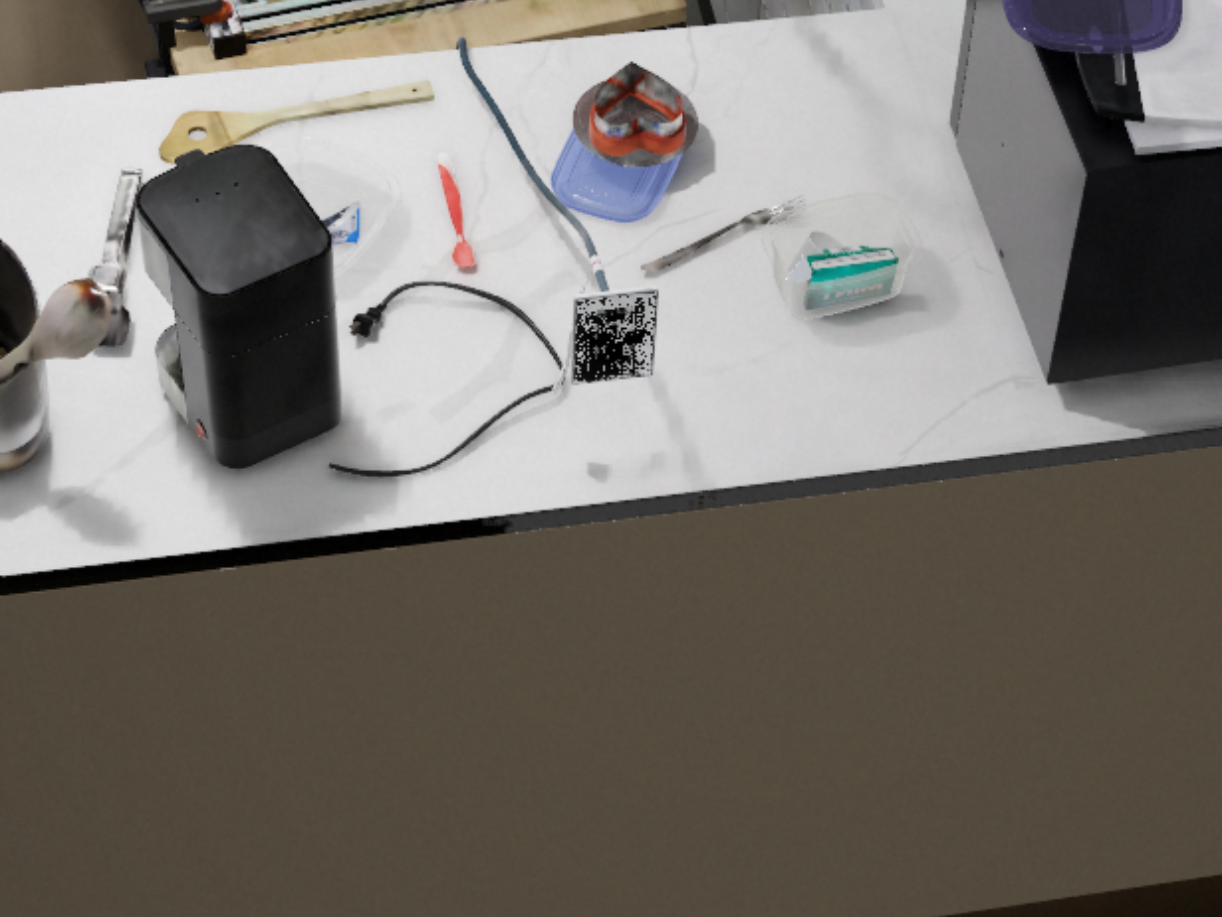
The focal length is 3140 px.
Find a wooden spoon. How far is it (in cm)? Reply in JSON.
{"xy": [56, 338], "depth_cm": 286.7}
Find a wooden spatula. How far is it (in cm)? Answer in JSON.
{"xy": [239, 124], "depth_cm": 330.5}
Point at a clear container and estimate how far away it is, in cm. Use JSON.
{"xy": [867, 225], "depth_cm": 324.1}
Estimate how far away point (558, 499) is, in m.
3.03
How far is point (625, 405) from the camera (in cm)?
311.2
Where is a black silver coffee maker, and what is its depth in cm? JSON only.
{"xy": [268, 320], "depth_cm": 289.1}
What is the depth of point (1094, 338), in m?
3.09
